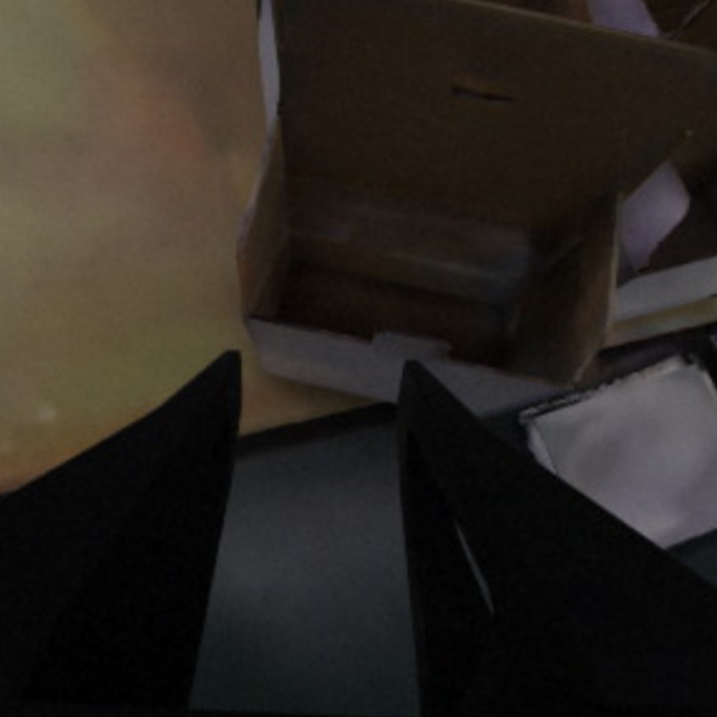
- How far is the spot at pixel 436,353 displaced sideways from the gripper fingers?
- 3.3 cm right
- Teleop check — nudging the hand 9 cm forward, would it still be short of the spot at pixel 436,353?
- no
